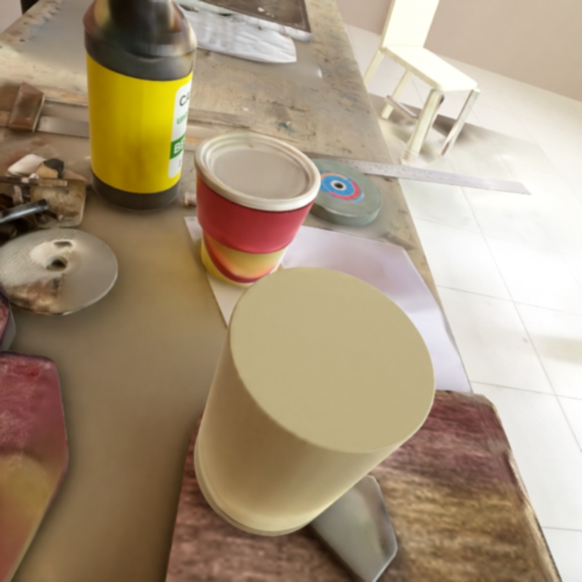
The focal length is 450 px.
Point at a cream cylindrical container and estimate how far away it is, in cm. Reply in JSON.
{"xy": [271, 455], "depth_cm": 19.4}
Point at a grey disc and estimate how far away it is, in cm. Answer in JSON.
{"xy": [42, 269], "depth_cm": 36.6}
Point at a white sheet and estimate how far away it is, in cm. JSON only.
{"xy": [229, 41], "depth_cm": 89.7}
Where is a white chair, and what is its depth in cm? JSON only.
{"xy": [407, 45], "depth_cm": 236.3}
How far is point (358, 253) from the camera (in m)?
0.55
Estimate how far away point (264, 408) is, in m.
0.18
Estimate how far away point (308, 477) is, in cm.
19.9
